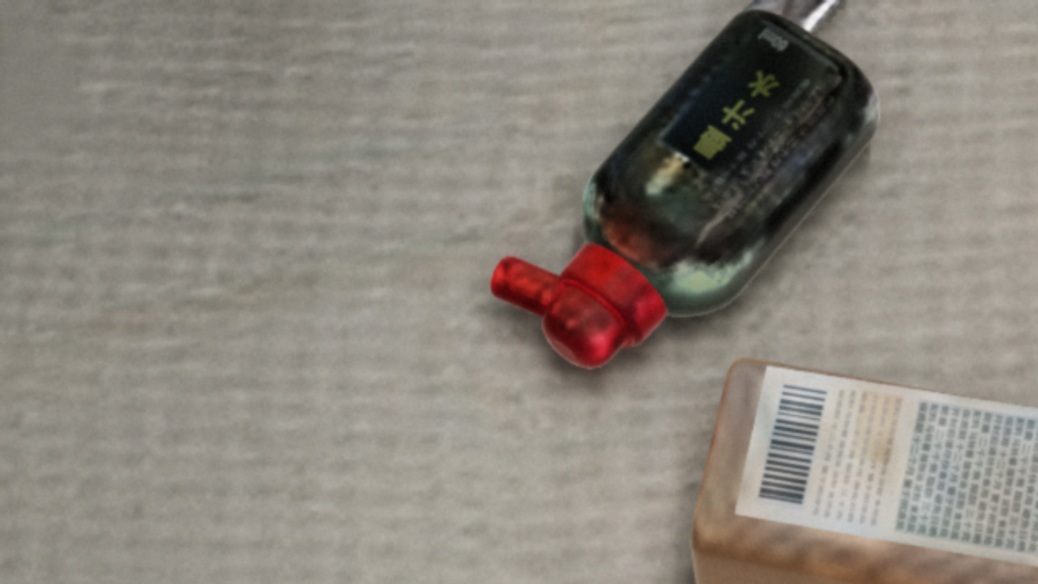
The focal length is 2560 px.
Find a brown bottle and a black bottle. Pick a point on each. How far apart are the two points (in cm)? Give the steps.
Brown bottle: pixel (879, 480), depth ~ 61.5 cm
Black bottle: pixel (698, 158), depth ~ 67.6 cm
Difference in the image plane ~ 9.3 cm
Depth difference = 67.6 - 61.5 = 6.1 cm
Distance = sqrt(difference in the image plane**2 + depth difference**2) = sqrt(9.3**2 + 6.1**2) = 11.1 cm
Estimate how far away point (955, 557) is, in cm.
60.6
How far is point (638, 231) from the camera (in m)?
0.670
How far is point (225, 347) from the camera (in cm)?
70.3
